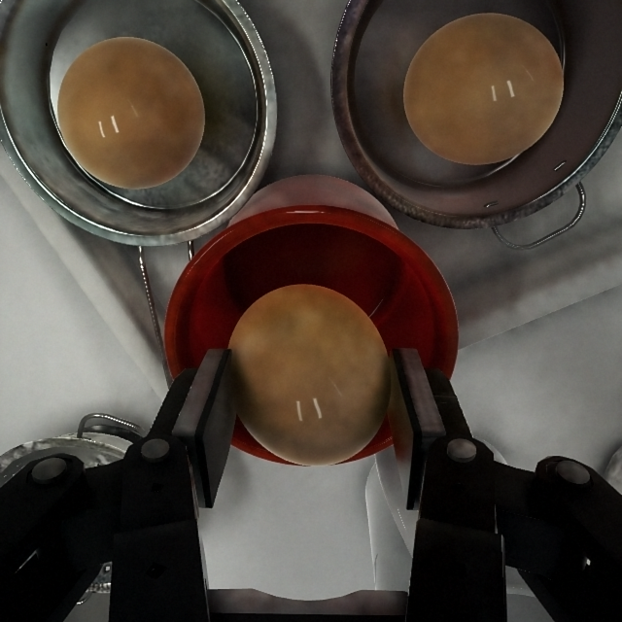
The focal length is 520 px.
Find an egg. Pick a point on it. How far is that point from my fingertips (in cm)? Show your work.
Where the fingertips would meet: pixel (311, 376), depth ≈ 14.6 cm
Egg: pixel (331, 369), depth ≈ 11.9 cm
Forward = object depth - fingertip depth = 11.9 - 14.6 = -2.7 cm
Right of the fingertips ≈ 0.5 cm
Down from the fingertips ≈ -0.5 cm
Total distance = √(forward² + right² + down²) = √((-2.7)² + 0.5² + (-0.5)²) = 2.8 cm
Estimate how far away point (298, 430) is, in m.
0.117
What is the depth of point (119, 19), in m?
0.193
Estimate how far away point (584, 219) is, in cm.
22.6
